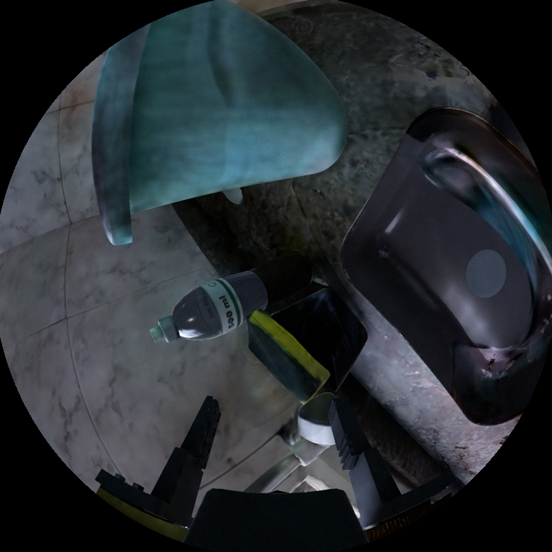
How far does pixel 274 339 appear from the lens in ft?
0.638

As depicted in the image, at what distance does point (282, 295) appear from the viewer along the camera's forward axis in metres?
0.264

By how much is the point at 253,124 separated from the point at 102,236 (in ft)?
1.618

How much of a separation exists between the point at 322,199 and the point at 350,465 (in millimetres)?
279

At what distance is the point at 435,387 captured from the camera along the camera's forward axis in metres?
0.191

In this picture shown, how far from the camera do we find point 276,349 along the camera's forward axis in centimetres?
19.4

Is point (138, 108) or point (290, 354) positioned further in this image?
point (290, 354)

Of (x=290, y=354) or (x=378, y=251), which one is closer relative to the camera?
(x=290, y=354)

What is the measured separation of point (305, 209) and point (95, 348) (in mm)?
399

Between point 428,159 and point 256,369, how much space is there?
1.437 feet

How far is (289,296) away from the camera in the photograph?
280 millimetres

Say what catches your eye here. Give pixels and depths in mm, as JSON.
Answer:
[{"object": "teal plastic container", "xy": [265, 111], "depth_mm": 79}, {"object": "clear bottle", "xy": [238, 291], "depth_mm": 217}]

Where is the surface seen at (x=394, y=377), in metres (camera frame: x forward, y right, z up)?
(0.244, 0.191, -0.164)

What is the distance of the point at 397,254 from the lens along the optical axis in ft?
1.002

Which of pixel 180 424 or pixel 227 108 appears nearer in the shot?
pixel 227 108

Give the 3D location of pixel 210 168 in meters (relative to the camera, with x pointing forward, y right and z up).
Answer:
(0.084, -0.033, 0.054)

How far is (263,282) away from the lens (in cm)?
24.3

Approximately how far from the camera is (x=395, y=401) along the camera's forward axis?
24.9cm
